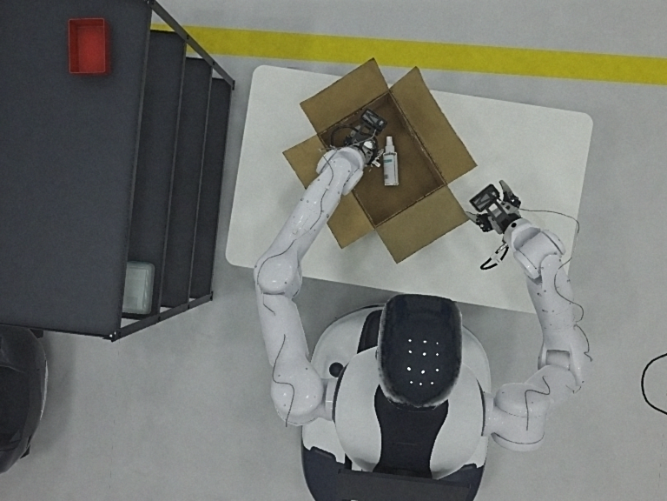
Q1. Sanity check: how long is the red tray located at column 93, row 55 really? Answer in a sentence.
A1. The object referred to as the red tray located at column 93, row 55 is roughly 0.13 m long.

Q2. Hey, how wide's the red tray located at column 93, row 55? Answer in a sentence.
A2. To fit around the red tray located at column 93, row 55, the fingers should spread 0.09 m.

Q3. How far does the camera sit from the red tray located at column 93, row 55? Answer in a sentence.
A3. The estimated depth of the red tray located at column 93, row 55 from the camera is 1.89 m.

